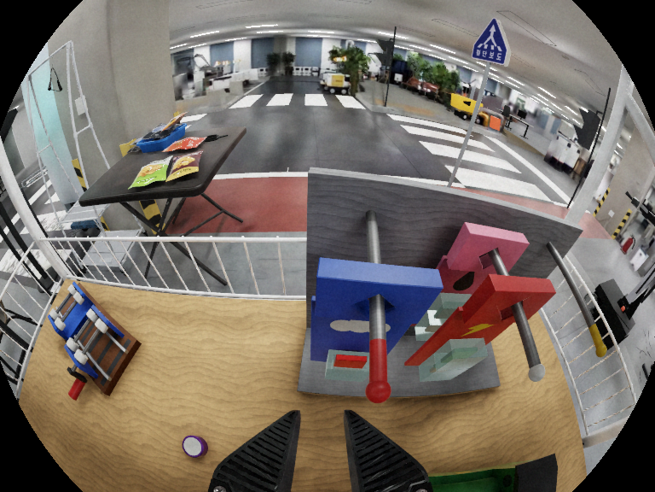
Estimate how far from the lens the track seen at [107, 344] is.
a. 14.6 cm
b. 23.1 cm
a. 14.6 cm
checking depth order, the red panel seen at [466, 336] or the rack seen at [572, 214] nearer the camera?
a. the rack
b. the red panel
b. the red panel
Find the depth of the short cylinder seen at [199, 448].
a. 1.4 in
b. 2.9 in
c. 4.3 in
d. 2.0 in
c. 4.3 in
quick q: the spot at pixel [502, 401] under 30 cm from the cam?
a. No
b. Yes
b. Yes
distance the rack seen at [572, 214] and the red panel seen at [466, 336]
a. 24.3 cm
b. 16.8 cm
a. 24.3 cm
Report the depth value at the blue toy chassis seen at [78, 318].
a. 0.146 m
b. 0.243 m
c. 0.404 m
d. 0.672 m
a. 0.146 m
